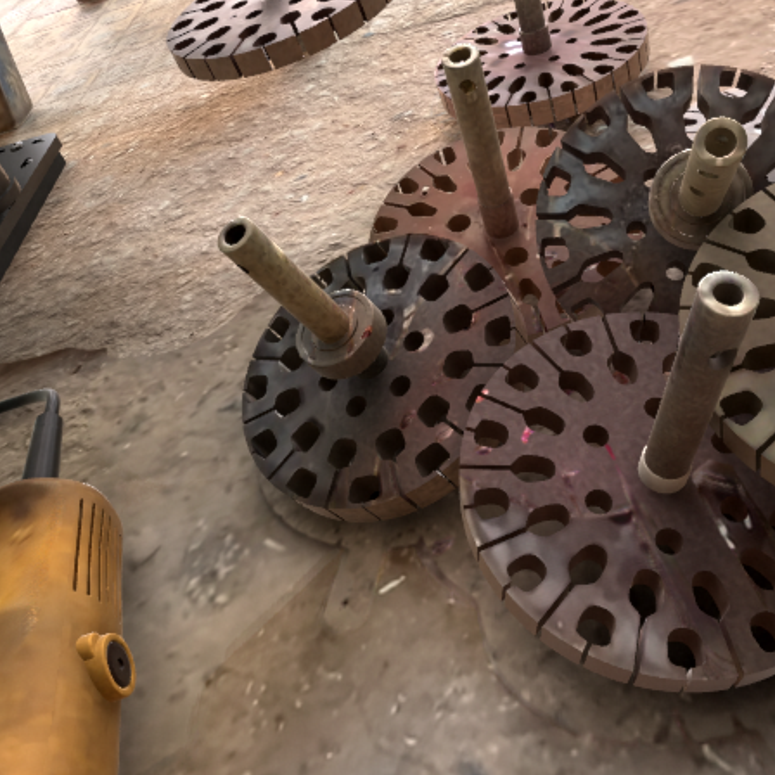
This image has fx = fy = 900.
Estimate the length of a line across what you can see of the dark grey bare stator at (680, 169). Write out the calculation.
Physical span ≈ 12.4 cm
Edge pixels: (548, 284), (773, 89)
Span in pixels = √((773 - 548)² + (284 - 89)²) = 298 px
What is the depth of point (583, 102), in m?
0.53
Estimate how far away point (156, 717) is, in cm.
34.2
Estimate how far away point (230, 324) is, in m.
0.51
